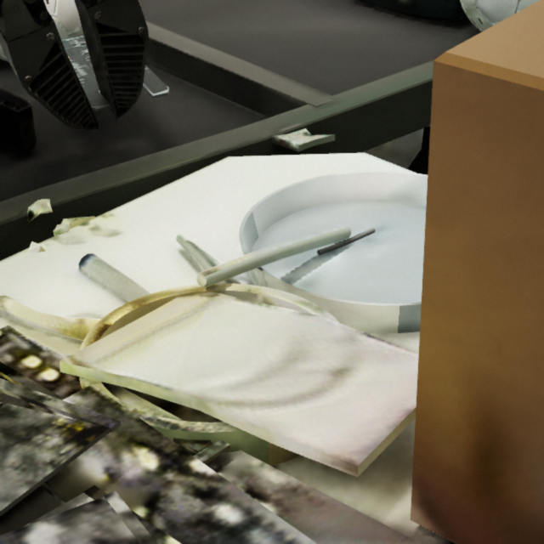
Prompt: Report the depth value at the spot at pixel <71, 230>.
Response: ~55.1 cm

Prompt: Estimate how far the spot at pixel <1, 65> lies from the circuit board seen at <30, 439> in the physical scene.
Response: ~42.2 cm

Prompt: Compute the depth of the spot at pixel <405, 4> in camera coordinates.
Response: ~81.9 cm

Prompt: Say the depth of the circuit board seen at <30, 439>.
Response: ~38.2 cm

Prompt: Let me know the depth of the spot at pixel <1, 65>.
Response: ~76.5 cm

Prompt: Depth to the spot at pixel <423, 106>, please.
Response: ~69.1 cm

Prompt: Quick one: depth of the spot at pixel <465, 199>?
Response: ~33.6 cm

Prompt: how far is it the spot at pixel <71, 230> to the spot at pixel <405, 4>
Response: ~34.1 cm

